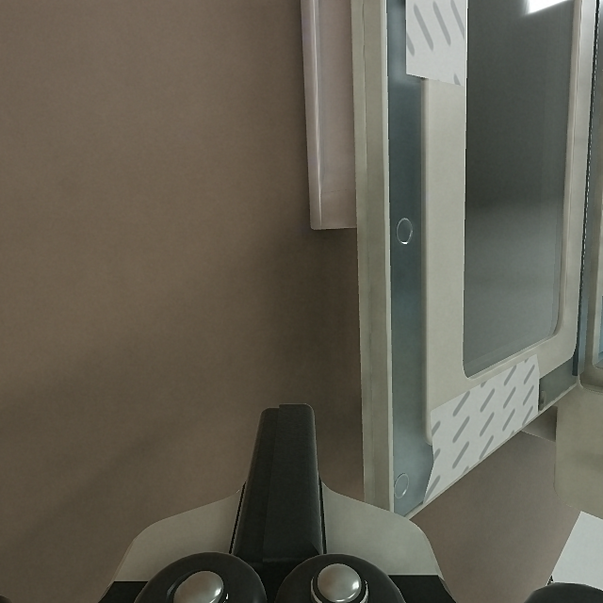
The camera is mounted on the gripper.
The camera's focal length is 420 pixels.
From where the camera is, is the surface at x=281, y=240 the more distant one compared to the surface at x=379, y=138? Yes.
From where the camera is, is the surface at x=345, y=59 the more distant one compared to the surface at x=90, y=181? Yes.
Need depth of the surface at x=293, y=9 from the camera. 12.6 centimeters, roughly.
